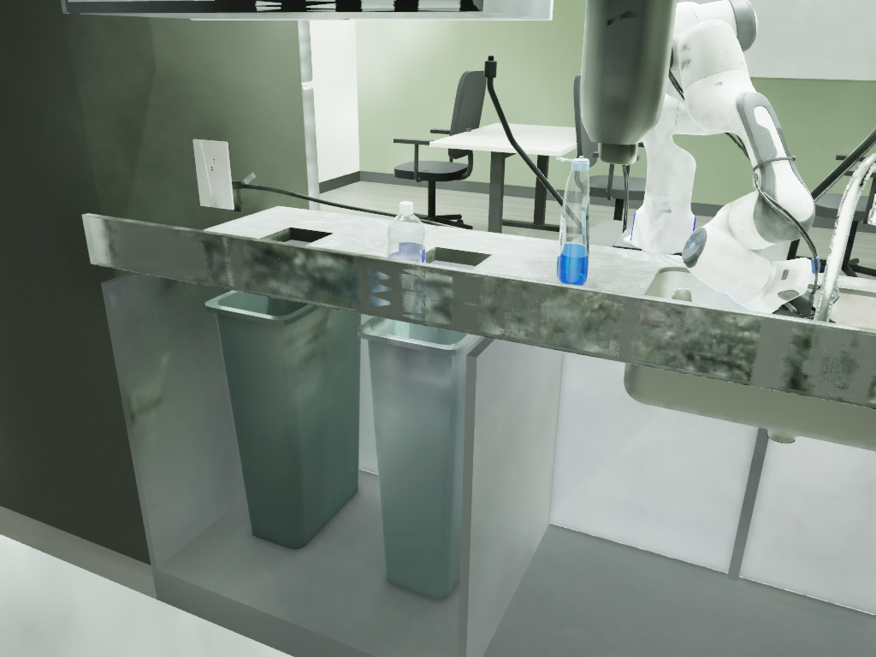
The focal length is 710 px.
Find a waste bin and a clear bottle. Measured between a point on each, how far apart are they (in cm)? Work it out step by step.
Waste bin: at (286, 421), depth ~ 162.5 cm
Clear bottle: at (570, 272), depth ~ 131.4 cm
Difference in the image plane ~ 67.4 cm
Depth difference = 162.5 - 131.4 = 31.1 cm
Distance = sqrt(difference in the image plane**2 + depth difference**2) = sqrt(67.4**2 + 31.1**2) = 74.2 cm
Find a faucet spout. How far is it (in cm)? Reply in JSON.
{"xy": [831, 264], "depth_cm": 92.7}
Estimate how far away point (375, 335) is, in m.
1.400
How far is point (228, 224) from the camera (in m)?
1.749
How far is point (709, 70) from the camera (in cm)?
121.6
